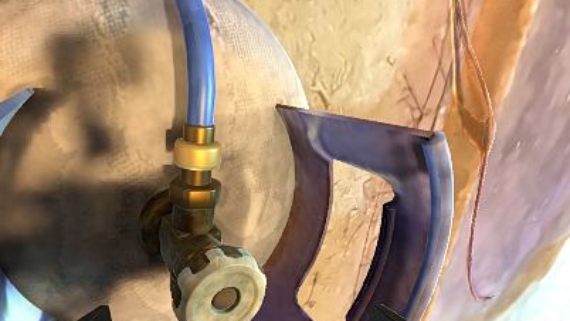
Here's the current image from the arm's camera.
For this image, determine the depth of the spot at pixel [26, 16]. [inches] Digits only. 5.4
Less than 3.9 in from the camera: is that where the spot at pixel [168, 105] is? No.
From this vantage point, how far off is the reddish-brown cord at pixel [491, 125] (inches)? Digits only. 36.9
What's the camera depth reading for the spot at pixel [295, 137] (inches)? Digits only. 8.6
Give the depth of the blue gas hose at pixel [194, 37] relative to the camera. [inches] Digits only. 5.2
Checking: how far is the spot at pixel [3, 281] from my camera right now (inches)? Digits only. 5.4
